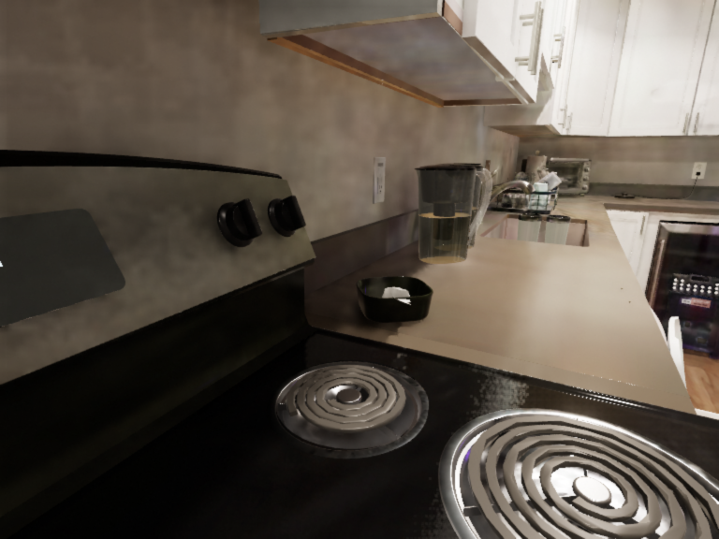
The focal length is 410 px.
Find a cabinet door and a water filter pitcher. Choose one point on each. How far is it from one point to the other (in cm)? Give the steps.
Cabinet door: pixel (498, 50), depth ≈ 71.4 cm
Water filter pitcher: pixel (435, 242), depth ≈ 111.0 cm
Gap in the image plane ≈ 31.1 cm
Depth gap = 111.0 − 71.4 = 39.6 cm
Straight-line distance = √(gap in the image plane² + depth gap²) = √(31.1² + 39.6²) = 50.4 cm
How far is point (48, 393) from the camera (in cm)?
33.9
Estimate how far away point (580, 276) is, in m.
1.035
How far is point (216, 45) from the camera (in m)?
0.606
